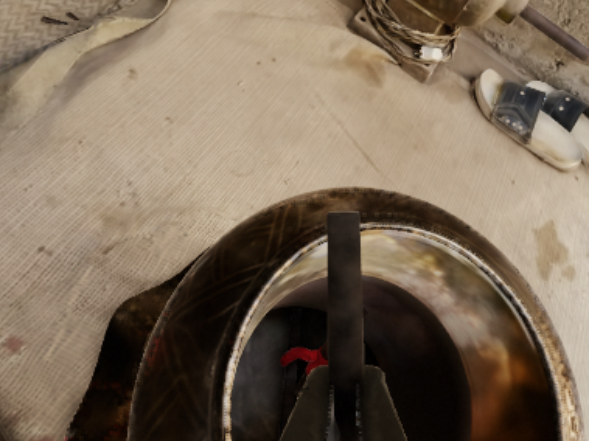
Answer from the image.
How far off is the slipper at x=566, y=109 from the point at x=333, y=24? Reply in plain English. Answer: The distance separating the point at x=333, y=24 and the slipper at x=566, y=109 is roughly 44.6 cm.
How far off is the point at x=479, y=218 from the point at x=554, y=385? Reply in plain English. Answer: The distance separating the point at x=554, y=385 and the point at x=479, y=218 is roughly 49.8 cm.
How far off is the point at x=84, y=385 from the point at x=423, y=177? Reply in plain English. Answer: The distance separating the point at x=423, y=177 and the point at x=84, y=385 is roughly 48.8 cm.
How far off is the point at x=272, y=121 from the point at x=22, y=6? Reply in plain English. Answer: The distance separating the point at x=22, y=6 and the point at x=272, y=121 is roughly 37.7 cm.
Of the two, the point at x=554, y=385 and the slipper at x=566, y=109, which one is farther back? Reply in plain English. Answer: As for the point at x=554, y=385 and the slipper at x=566, y=109, the farther away is the slipper at x=566, y=109.
